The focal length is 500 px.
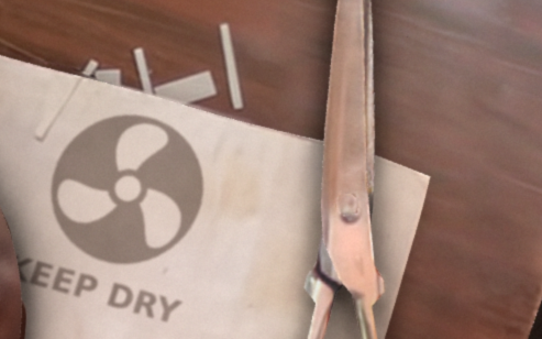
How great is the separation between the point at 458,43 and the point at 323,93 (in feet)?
0.14

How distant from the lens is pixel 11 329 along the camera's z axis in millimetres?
140

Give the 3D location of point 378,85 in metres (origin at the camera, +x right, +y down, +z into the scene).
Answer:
(0.033, -0.025, 0.146)

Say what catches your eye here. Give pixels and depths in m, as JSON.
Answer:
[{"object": "metal scissors", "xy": [347, 122], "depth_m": 0.137}]

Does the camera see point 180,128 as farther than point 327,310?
Yes

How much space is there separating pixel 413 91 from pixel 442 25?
22 mm

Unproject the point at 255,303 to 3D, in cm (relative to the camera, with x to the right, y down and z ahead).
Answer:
(-0.4, 3.8, 14.0)

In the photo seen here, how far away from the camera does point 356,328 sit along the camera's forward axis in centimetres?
13.6

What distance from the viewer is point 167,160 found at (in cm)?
15.2

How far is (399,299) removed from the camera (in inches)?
5.39

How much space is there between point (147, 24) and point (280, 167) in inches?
2.35

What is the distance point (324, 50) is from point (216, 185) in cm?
5.1

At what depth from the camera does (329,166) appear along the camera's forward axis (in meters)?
0.14

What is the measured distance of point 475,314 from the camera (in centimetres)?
13.3

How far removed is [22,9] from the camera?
0.551ft

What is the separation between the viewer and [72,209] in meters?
0.15
